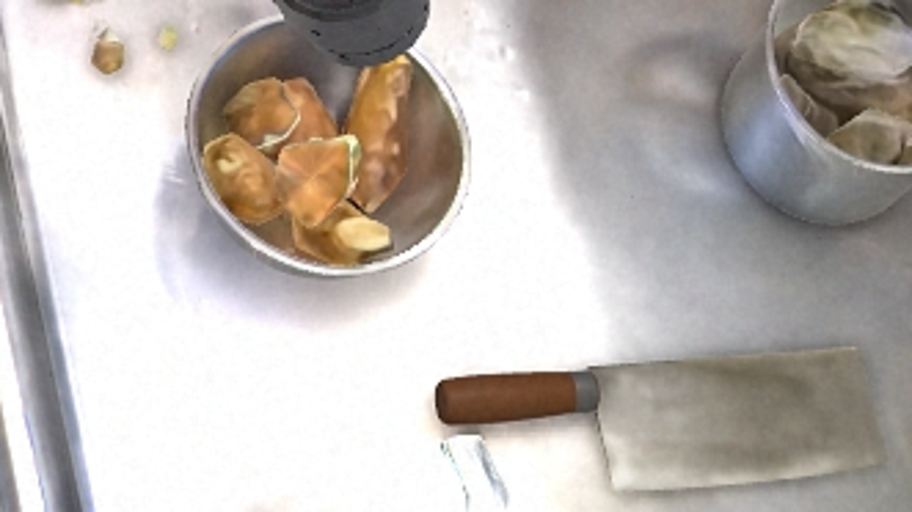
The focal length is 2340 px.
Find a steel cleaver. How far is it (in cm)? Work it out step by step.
Location: (825, 428)
Edge pixels: (656, 360), (665, 489)
Size in pixels = √((665 - 656)² + (489 - 360)²) = 129 px
Actual size ≈ 8.3 cm
Distance from the camera = focal length · actual size / size in pixels = 2340 · 8.3 / 129 = 150.6 cm
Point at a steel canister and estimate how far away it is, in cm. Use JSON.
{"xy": [803, 155], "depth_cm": 148.5}
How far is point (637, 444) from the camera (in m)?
1.448
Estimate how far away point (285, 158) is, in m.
1.397
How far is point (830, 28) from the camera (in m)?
1.523
